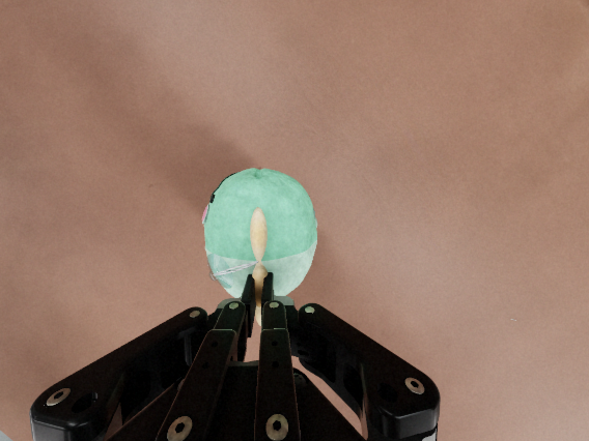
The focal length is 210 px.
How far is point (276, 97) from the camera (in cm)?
31.7
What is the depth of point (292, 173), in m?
0.330
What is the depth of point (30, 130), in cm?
32.0
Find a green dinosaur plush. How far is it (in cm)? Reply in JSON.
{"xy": [270, 230], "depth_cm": 15.1}
